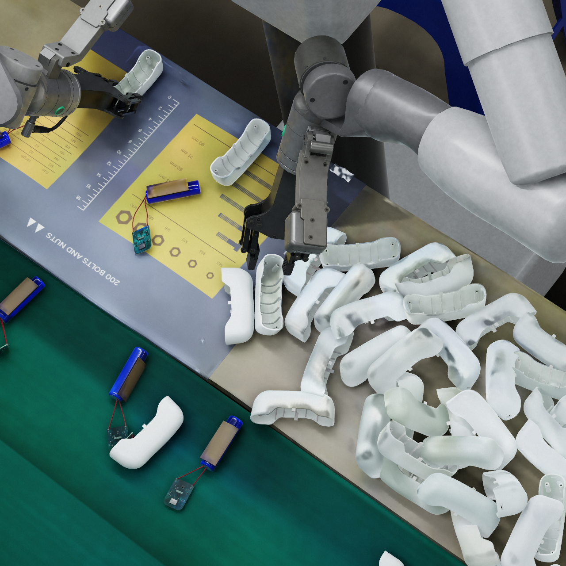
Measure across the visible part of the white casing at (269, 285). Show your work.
Actual span ≈ 10.0 cm
Opposite edges: (268, 335), (270, 253)
Apparent span = √((270 - 268)² + (335 - 253)²) = 82 px
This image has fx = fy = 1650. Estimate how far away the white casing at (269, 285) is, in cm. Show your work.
Depth = focal length · actual span / apparent span = 1650 · 10.0 / 82 = 201.2 cm
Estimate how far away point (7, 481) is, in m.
1.928
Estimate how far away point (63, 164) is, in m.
2.098
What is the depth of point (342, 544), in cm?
185.2
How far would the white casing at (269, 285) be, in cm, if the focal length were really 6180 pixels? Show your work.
Depth = focal length · actual span / apparent span = 6180 · 10.0 / 82 = 753.7 cm
